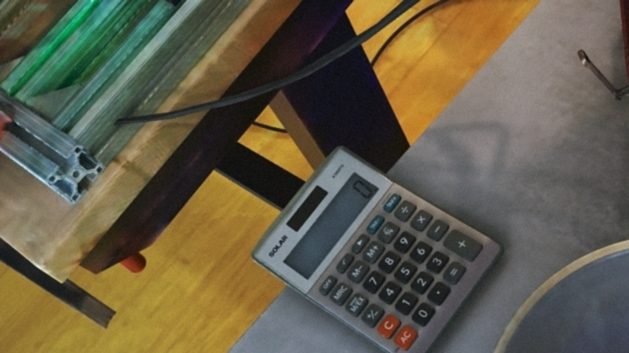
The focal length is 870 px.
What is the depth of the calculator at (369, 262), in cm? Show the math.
Physical size ≈ 10.2 cm
Edge pixels: (333, 316), (418, 193)
Size in pixels = √((418 − 333)² + (316 − 193)²) = 150 px
Distance from the camera = focal length × physical size / size in pixels = 870 × 10.2 / 150 = 59.2 cm
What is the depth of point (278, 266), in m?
0.59
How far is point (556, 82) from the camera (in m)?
0.62
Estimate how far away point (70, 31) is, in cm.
71.8
